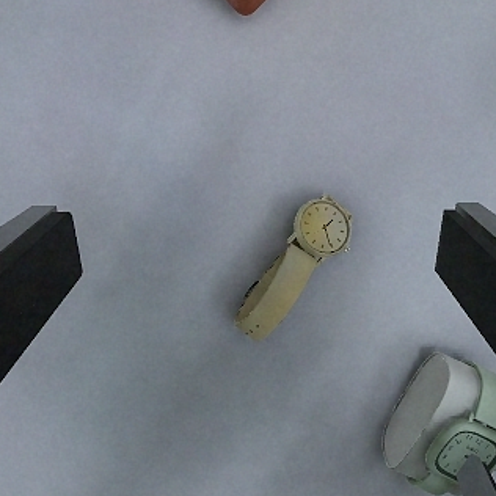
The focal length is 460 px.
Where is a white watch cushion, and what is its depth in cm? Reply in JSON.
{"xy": [404, 435], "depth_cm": 25.7}
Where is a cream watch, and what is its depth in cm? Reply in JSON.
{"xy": [292, 273], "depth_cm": 22.9}
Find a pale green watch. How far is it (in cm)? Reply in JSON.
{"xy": [488, 443], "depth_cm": 23.0}
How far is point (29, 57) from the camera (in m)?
0.245
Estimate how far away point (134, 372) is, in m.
0.271
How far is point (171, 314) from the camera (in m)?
0.268
